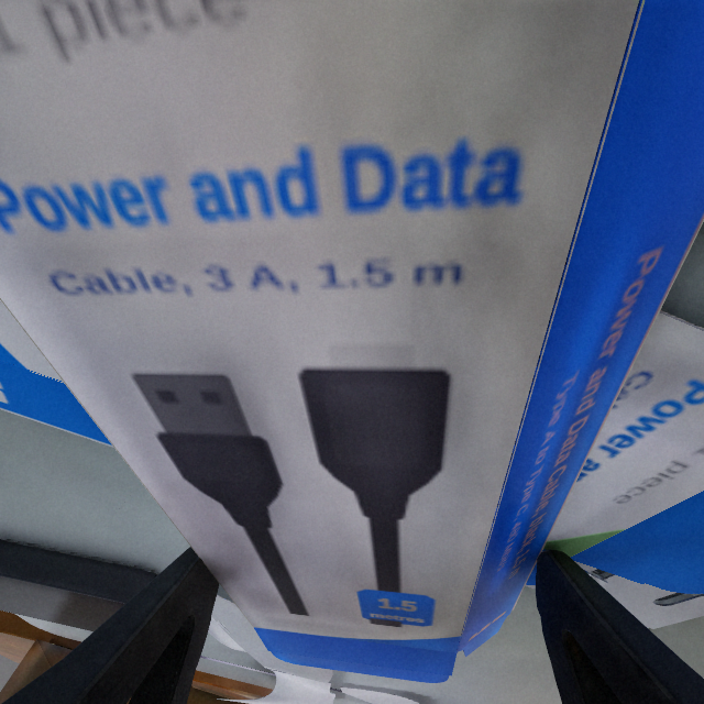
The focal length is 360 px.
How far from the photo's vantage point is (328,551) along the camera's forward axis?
74 mm

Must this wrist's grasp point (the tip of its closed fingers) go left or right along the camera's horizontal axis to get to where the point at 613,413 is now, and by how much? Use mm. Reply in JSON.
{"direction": "right", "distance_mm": 37}

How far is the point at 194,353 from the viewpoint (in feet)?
0.15

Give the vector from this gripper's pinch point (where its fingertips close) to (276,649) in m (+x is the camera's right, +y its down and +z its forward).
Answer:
(-0.031, 0.049, 0.032)

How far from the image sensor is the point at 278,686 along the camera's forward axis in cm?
22.2

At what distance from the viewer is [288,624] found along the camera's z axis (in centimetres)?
10.7

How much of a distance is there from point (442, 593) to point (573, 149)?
8.6cm

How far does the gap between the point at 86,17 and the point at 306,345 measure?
1.22 inches

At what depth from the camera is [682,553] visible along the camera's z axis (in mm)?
80

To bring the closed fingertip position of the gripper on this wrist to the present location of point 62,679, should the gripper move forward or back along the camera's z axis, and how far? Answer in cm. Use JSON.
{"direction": "back", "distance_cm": 3.8}

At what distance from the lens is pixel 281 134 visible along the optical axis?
0.094ft

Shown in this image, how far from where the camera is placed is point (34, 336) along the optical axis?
46 mm

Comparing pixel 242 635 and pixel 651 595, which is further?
pixel 242 635

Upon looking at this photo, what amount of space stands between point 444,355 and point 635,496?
6.2 centimetres

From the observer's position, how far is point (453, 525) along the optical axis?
6.1 centimetres

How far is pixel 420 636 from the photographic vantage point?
9.9 centimetres

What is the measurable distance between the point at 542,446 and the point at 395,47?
0.165ft

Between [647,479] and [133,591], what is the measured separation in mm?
194

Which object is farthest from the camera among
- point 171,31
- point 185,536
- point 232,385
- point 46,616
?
point 46,616

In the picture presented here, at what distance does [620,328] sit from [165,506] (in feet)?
0.27

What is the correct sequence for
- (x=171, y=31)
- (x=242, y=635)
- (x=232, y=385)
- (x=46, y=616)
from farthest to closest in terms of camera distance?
(x=46, y=616), (x=242, y=635), (x=232, y=385), (x=171, y=31)

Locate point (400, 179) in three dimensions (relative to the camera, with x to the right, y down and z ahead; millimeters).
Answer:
(4, -14, 30)

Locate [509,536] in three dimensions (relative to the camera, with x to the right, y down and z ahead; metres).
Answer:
(0.030, 0.035, 0.068)

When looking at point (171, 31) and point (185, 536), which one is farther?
point (185, 536)

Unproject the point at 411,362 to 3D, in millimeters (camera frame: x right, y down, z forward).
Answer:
(7, 1, 41)

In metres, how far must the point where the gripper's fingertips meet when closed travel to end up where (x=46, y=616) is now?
0.23

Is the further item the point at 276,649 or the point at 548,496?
the point at 276,649
